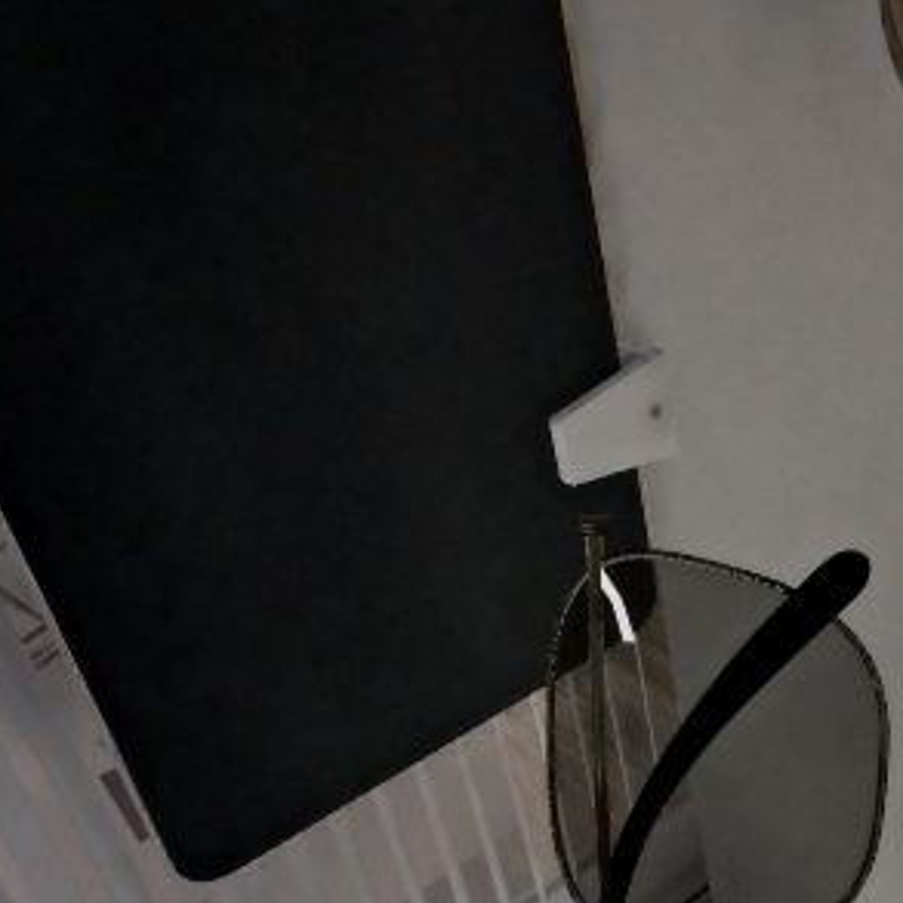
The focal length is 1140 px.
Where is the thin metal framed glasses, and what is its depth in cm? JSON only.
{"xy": [651, 781], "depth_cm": 14.3}
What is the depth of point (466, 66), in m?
0.396
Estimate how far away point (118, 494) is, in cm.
37.0
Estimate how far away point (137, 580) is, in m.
0.382
